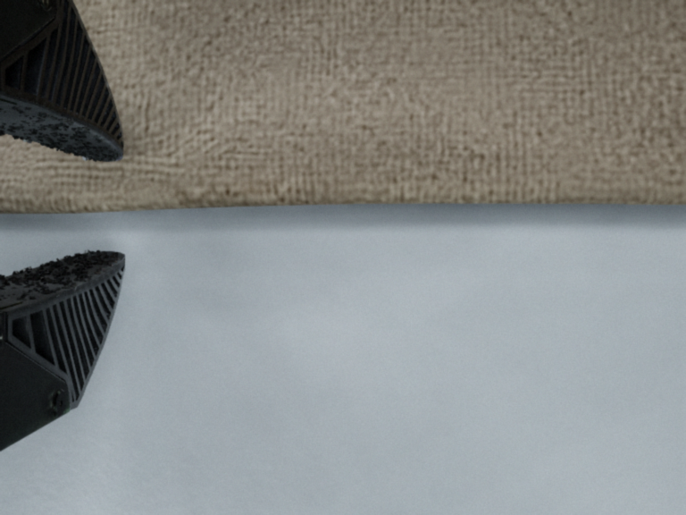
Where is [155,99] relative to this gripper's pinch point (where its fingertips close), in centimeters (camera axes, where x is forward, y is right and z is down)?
(0.2, 1.3, -2.9)

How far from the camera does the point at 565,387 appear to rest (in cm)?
19.1

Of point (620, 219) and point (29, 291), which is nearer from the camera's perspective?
point (29, 291)

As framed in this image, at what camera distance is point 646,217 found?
0.191m

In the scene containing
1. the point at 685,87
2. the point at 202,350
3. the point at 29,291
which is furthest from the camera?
the point at 202,350

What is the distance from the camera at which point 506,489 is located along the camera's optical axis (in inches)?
7.52

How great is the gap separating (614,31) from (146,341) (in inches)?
5.92

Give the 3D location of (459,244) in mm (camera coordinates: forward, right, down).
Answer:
(197, 31, -3)

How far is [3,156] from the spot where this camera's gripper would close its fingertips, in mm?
37

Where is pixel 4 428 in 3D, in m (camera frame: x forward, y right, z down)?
(0.133, -0.061, 0.031)

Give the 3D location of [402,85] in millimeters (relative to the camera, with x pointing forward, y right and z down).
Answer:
(194, 16, -45)

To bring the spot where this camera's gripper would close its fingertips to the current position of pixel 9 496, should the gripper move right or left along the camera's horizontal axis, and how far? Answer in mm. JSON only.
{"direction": "left", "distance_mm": 31}

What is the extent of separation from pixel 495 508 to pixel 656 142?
10.2 cm

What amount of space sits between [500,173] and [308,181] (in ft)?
0.163

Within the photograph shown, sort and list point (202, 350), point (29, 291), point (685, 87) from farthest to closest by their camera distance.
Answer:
point (202, 350), point (685, 87), point (29, 291)

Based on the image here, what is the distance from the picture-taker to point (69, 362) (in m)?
0.158

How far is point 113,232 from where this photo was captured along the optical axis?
0.212 meters

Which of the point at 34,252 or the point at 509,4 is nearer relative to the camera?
the point at 509,4

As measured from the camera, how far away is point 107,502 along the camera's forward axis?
0.676 feet

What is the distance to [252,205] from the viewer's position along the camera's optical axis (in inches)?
7.86

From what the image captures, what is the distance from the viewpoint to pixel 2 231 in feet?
0.712

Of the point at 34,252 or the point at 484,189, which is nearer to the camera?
the point at 484,189

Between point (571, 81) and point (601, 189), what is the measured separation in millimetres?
29

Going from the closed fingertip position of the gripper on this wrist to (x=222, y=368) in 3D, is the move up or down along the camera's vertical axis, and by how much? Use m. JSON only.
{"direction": "down", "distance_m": 0.045}

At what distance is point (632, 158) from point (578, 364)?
0.177 feet

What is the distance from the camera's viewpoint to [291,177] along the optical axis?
195 millimetres

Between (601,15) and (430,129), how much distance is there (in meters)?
0.052
